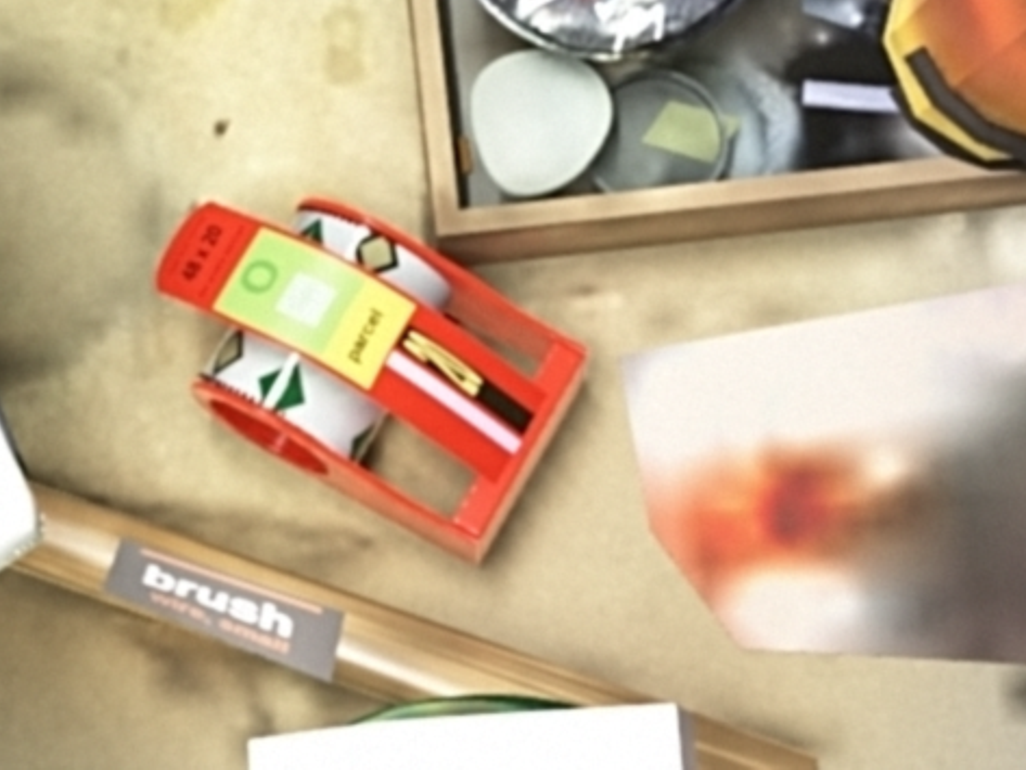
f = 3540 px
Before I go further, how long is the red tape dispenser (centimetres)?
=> 10.2 cm
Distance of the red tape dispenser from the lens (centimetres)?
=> 83.9 cm
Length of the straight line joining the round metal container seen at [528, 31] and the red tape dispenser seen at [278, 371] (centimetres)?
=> 10.6 cm
